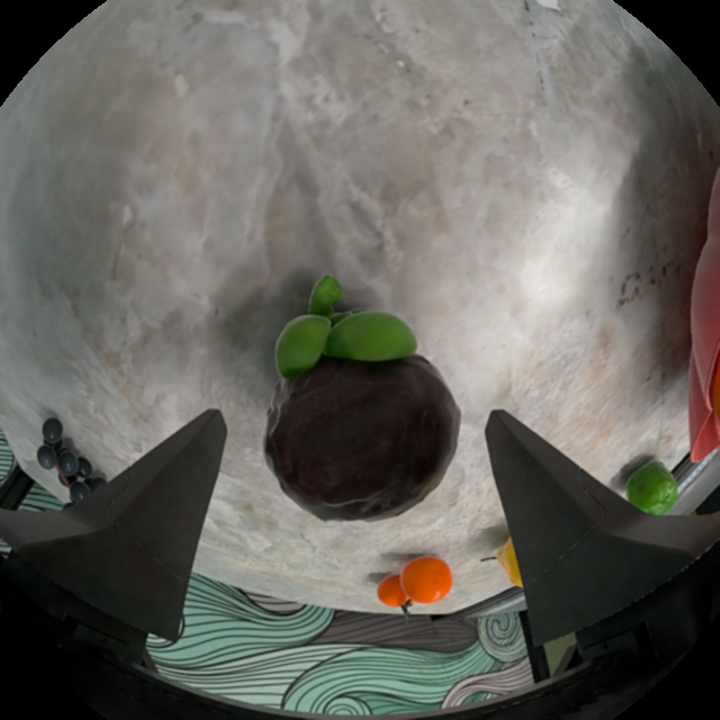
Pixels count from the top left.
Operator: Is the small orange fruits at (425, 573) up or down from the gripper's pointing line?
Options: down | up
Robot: down
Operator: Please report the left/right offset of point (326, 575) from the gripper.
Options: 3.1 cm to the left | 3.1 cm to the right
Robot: 3.1 cm to the left
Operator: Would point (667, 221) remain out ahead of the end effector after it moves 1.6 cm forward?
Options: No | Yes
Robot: Yes
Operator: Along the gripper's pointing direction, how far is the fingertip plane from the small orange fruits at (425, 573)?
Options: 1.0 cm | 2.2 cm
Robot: 1.0 cm
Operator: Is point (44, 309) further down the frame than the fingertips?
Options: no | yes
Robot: no
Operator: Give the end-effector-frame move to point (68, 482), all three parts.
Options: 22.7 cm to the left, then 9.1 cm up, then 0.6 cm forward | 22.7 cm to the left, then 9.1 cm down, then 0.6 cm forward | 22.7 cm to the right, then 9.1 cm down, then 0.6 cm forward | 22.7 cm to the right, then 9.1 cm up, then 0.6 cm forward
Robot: 22.7 cm to the left, then 9.1 cm down, then 0.6 cm forward
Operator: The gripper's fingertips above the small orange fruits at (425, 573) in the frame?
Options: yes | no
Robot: yes
